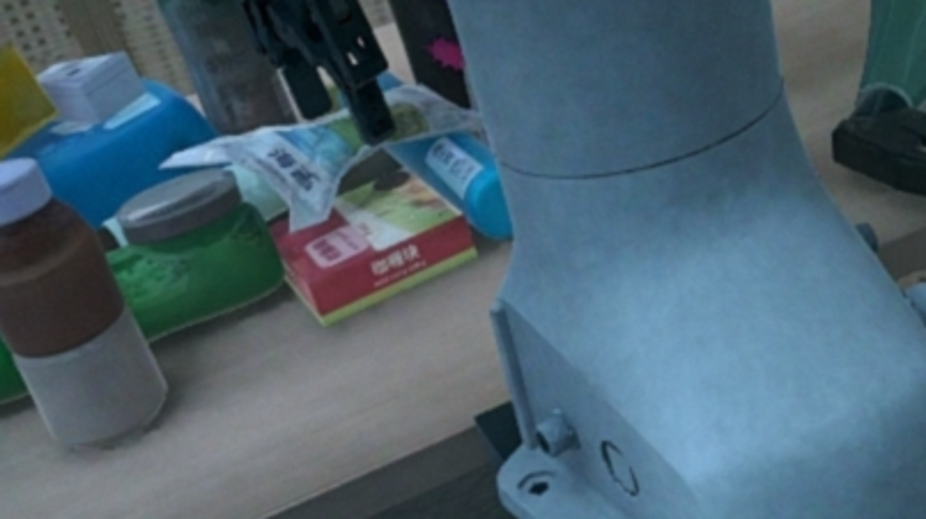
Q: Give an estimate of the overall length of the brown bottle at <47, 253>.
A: 12.3 cm.
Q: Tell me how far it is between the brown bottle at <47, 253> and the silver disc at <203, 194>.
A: 12.2 cm.
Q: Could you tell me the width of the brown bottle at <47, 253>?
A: 6.0 cm.
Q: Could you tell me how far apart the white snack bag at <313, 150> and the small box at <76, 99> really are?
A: 20.4 cm.
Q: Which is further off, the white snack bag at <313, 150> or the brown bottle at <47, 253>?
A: The white snack bag.
